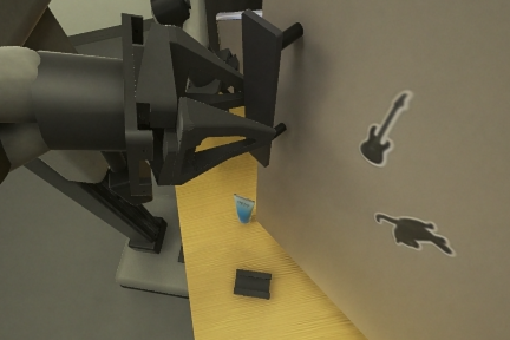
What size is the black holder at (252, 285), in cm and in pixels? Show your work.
Actual span ≈ 8.1 cm
Opposite edges: (235, 281), (268, 286)
Apparent span = √((268 - 235)² + (286 - 281)²) = 33 px
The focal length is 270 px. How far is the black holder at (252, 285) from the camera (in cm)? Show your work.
Distance = focal length × actual span / apparent span = 270 × 8.1 / 33 = 66.3 cm
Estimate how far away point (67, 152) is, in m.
0.478
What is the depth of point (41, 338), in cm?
136.5
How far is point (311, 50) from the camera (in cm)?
17.7
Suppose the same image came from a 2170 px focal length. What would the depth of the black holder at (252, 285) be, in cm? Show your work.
Distance = focal length × actual span / apparent span = 2170 × 8.1 / 33 = 532.6 cm
